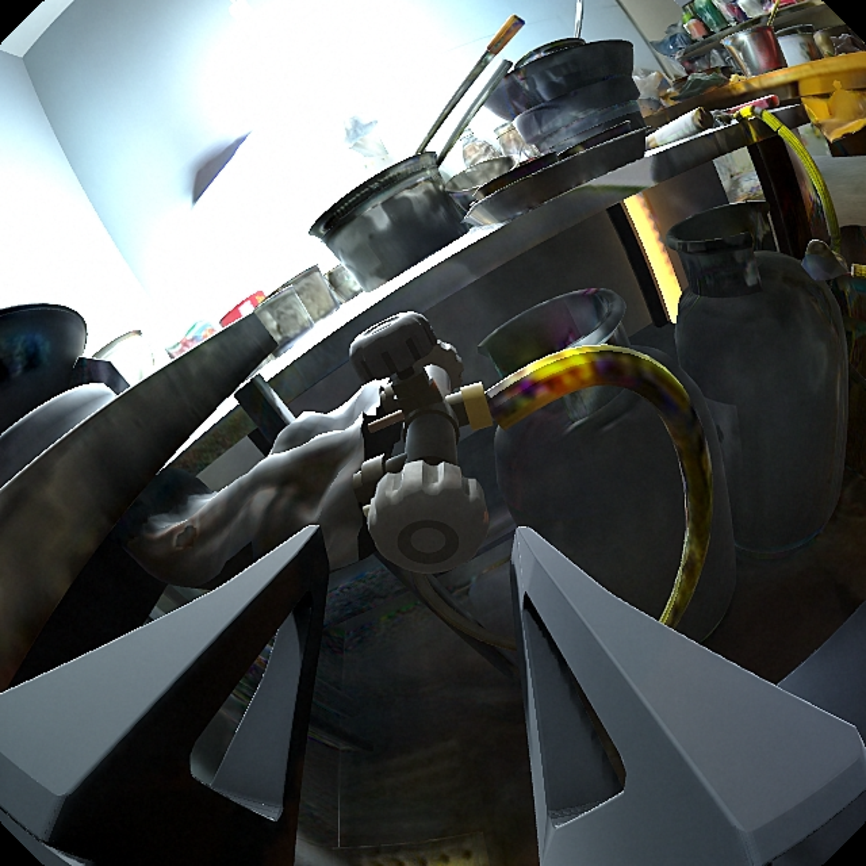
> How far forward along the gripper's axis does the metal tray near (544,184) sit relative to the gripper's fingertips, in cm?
about 37.2 cm
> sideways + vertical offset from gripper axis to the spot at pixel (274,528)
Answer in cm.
left: 4.8 cm and down: 1.8 cm
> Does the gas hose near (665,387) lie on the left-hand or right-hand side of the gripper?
right
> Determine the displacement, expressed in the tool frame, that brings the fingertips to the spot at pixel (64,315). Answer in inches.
left: 10.0 in, up: 2.0 in and forward: 5.4 in
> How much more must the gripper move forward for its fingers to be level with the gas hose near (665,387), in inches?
about 2.3 in
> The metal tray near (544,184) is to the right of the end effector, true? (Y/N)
Y
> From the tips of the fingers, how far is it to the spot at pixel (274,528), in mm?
about 57 mm
